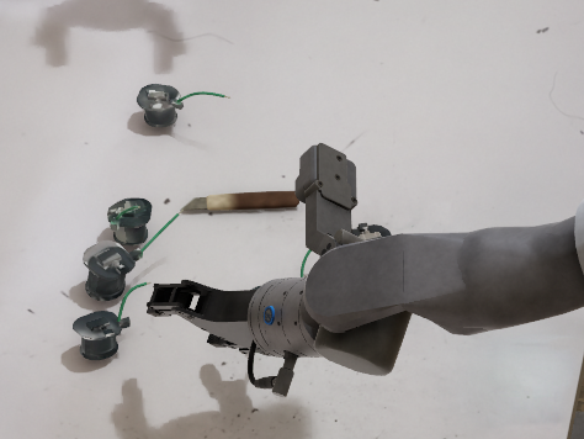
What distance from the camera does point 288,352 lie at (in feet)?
6.302

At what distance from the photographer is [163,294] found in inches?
80.58

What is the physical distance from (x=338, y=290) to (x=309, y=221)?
15.0 cm

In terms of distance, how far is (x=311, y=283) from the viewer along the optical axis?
1.830 metres

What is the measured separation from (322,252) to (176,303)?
5.63 inches

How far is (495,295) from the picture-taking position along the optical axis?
1.781 meters

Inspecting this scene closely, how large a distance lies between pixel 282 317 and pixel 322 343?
0.232ft

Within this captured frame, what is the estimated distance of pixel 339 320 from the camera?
1.807 meters

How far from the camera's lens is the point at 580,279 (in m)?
1.762

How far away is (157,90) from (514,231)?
23.40 inches

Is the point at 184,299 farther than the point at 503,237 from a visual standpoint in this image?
Yes

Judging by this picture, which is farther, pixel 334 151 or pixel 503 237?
pixel 334 151

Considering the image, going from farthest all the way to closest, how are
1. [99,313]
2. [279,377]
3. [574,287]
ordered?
[99,313] > [279,377] > [574,287]

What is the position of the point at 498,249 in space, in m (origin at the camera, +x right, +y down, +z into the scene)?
(0.135, 0.020, 1.785)

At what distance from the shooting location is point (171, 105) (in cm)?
230.3

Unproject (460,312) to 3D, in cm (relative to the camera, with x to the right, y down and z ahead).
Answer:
(11.1, 6.1, 179.2)

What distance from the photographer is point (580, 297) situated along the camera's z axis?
1.774 meters
